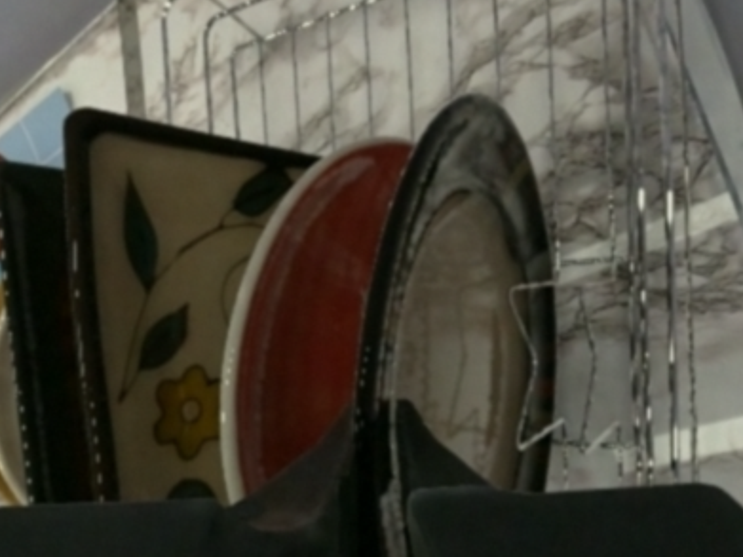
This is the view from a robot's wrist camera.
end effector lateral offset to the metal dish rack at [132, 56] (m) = 0.16 left
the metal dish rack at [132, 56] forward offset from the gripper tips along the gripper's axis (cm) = 26
